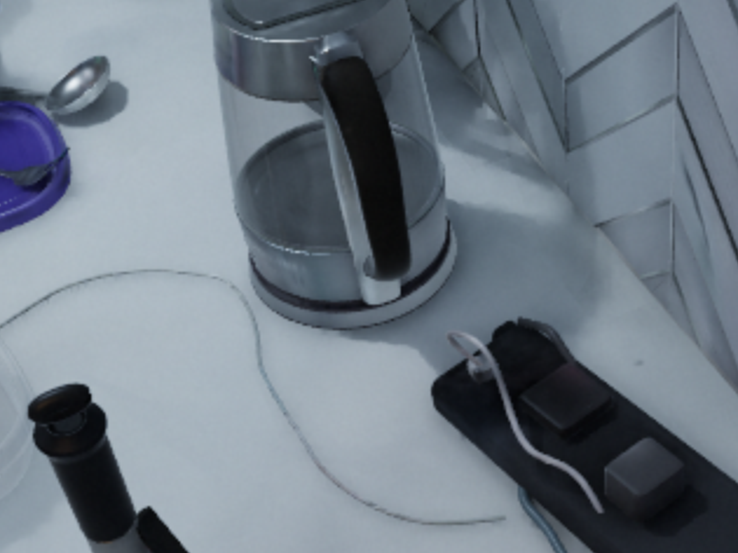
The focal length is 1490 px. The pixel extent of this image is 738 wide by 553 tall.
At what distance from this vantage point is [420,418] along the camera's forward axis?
3.301 ft

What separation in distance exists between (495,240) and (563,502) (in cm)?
27.7

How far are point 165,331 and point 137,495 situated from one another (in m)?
0.15

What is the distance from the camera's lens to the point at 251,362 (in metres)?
1.06

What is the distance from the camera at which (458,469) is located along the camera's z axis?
969 millimetres

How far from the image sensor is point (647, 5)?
0.91 m

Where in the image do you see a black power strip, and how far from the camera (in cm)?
(593, 441), 93.3 cm

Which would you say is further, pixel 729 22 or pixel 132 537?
pixel 729 22

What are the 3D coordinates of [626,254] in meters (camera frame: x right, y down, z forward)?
(0.188, -0.016, 1.086)

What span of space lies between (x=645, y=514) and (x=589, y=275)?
25.4 cm

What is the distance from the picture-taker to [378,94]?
3.029ft

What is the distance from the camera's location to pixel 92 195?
48.27 inches

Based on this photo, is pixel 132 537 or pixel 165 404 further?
pixel 165 404

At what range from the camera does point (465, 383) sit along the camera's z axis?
98.5cm

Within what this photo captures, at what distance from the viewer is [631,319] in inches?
41.26

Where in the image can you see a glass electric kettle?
(340,87)

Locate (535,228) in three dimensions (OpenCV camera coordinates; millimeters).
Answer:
(126, -36, 1130)

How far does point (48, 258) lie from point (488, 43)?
38.7 cm
